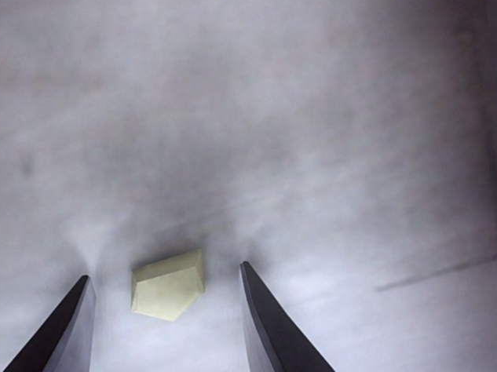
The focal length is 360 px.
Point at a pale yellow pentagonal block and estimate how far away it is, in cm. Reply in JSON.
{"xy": [169, 283], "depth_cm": 10.7}
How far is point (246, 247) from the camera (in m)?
0.11
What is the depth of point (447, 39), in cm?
9.7
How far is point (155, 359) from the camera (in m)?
0.12
